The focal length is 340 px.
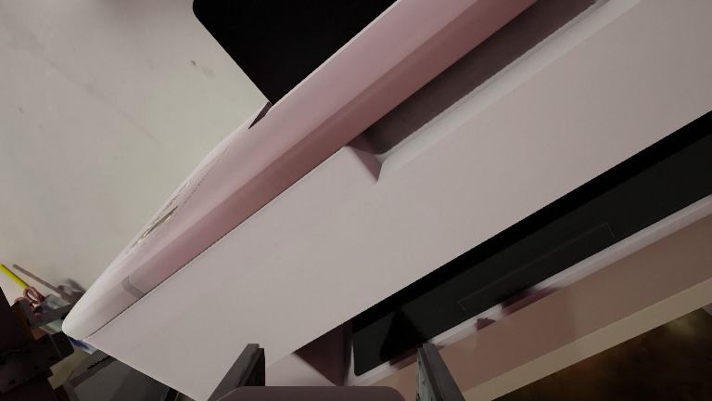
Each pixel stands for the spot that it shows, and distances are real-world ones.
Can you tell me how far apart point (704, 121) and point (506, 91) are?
0.142m

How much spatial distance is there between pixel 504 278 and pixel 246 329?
0.133 metres

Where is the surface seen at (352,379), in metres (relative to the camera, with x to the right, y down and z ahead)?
(-0.002, 0.110, 0.211)

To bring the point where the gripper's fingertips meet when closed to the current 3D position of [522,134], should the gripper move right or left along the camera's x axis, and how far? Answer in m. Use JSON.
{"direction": "right", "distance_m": 0.068}

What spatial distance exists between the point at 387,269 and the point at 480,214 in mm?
48

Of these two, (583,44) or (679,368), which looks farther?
(679,368)

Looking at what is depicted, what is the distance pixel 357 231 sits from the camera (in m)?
0.147

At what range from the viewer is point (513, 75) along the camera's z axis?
0.127 meters

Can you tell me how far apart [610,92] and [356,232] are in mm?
107

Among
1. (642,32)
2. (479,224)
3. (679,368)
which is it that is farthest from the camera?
(679,368)

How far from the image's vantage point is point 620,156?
5.34 inches

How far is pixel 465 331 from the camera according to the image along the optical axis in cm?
18.9

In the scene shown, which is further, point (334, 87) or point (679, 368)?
point (679, 368)

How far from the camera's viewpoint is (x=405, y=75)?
0.115m

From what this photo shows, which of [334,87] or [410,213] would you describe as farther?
[334,87]

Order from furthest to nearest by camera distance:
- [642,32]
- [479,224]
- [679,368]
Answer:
[679,368] > [479,224] > [642,32]

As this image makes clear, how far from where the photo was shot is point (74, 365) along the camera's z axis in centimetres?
65.6

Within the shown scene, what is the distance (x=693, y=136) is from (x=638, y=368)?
79.4 cm

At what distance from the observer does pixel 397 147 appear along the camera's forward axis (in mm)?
144

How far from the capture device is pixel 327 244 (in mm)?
149

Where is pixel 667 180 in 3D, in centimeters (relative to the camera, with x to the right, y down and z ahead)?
(15.4, -1.0, 17.0)

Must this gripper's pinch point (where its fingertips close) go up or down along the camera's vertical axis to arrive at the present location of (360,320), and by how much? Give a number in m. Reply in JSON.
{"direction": "down", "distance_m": 0.020}

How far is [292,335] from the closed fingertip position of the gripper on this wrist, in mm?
62

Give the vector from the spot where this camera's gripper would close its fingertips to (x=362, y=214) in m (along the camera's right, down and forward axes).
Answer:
(0.008, -0.057, 0.020)

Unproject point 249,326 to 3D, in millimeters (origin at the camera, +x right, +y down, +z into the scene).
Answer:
(-53, 63, 172)

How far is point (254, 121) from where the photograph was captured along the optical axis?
328 mm

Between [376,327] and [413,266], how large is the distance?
0.277 ft
